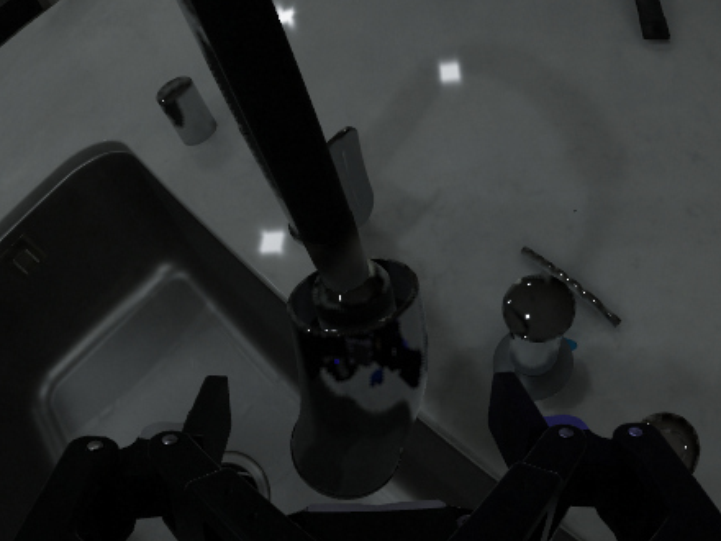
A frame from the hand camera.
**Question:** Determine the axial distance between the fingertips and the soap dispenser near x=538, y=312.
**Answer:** 6.2 cm ahead.

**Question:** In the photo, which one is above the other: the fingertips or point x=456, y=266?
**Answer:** In the photo, point x=456, y=266 is above the fingertips.

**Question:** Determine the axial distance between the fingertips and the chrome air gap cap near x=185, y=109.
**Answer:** 34.9 cm ahead.

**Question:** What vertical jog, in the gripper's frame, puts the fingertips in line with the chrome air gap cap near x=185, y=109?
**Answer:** You'd move 11.0 cm up.

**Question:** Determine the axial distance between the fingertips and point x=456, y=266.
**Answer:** 18.5 cm ahead.

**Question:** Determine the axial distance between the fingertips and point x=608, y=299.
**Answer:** 13.1 cm ahead.

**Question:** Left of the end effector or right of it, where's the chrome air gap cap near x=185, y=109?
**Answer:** Easy: left.

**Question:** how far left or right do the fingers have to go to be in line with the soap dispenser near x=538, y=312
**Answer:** About 8.9 cm to the right, I think.

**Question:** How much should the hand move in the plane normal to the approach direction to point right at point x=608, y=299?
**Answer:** Go 17.1 cm to the right and 1.9 cm down.

